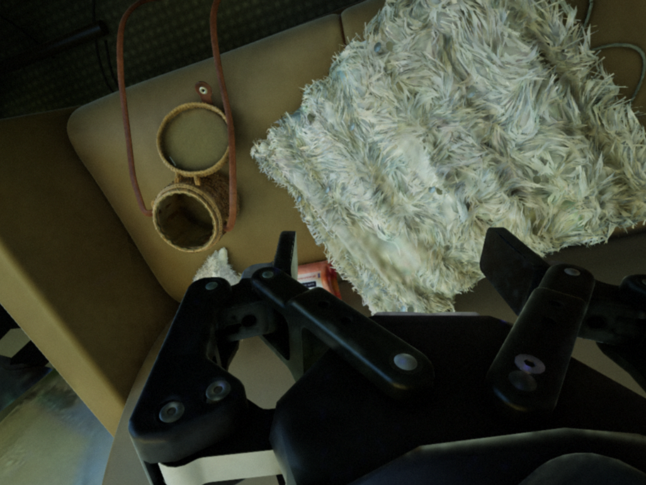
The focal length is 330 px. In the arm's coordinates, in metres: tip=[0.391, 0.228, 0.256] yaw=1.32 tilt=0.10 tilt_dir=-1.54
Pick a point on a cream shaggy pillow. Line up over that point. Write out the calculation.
Cream shaggy pillow: pixel (443, 92)
Spot straight below the gripper: (368, 127)
Error right in the picture ≈ 0.086 m
Error up in the picture ≈ 0.043 m
Picture right, in the arm's axes = (cos(yaw), sin(yaw)) = (cos(1.32), sin(1.32)) = (0.248, 0.969)
Picture up, in the arm's axes = (-sin(yaw), cos(yaw)) = (-0.969, 0.248)
Move = error right × picture right + error up × picture up = 0.086 × (0.248, 0.969) + 0.043 × (-0.969, 0.248) = (-0.020, 0.094) m
Goal = tip + move = (0.391, 0.228) + (-0.020, 0.094) = (0.371, 0.322) m
Distance to move = √((-0.020)² + 0.094²) = 0.096 m
Already lined up (within 0.02 m)? 0.096 ≥ 0.02, so no
